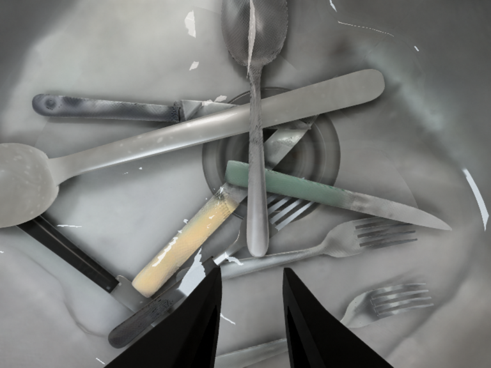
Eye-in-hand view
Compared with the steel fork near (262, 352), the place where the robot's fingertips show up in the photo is higher.
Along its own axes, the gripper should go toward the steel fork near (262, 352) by 1 cm right and 11 cm down.
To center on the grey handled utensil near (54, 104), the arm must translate left.
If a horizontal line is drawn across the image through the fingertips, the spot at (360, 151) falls above it.
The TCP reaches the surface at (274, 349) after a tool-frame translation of 2 cm right, 10 cm down and 4 cm forward.
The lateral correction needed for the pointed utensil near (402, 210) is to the right.
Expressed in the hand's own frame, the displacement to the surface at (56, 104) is 13 cm left, 7 cm up and 8 cm forward.
